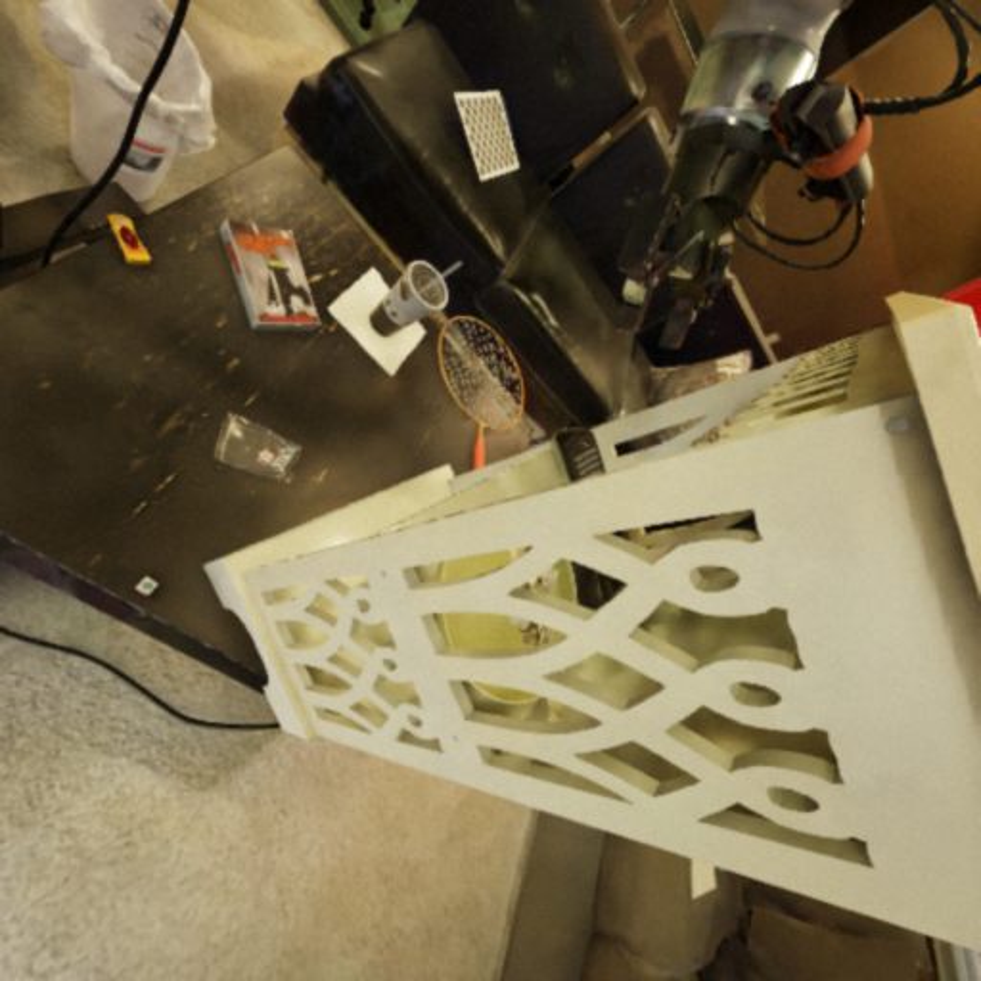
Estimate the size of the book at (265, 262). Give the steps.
True size ≈ 17.9 cm
Edges: (253, 224), (287, 331)
Apparent size = √((287 − 253)² + (331 − 224)²) = 112 px
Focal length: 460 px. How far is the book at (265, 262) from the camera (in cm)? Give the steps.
Distance from the camera = focal length × true size / apparent size = 460 × 17.9 / 112 = 73.5 cm
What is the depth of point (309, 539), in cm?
65.1
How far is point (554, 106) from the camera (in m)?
1.414
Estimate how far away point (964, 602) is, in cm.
15.5
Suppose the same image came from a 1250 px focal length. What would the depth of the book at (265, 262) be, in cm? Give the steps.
Distance from the camera = focal length × true size / apparent size = 1250 × 17.9 / 112 = 199.8 cm
